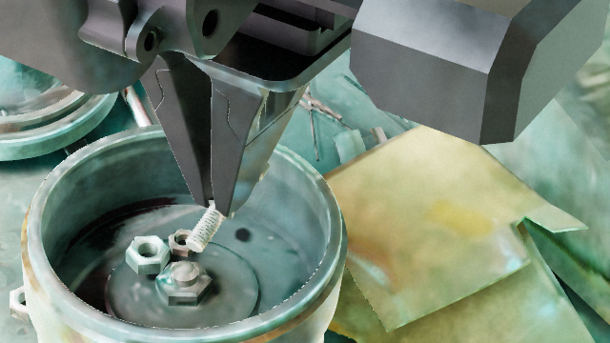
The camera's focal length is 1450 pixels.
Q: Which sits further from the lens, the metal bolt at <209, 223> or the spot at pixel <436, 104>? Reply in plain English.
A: The metal bolt at <209, 223>, by depth.
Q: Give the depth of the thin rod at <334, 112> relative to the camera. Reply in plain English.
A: 58.9 cm from the camera.
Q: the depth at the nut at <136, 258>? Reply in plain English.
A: 45.7 cm from the camera.
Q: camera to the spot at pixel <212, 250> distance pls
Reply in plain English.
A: Its depth is about 47.0 cm.
